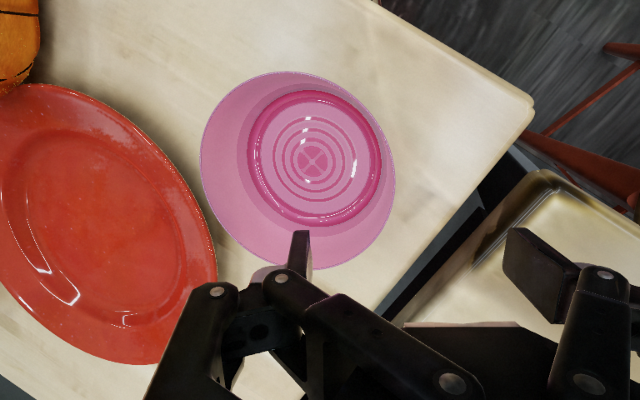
As far as I can tell, the pink bowl seen at (304,137) is 9.5 inches from the camera.
The range from the camera to point (523,382) is 2.9 inches.
Between the stool seen at (571,158) and point (123,340), the object deeper in the scene is the stool seen at (571,158).
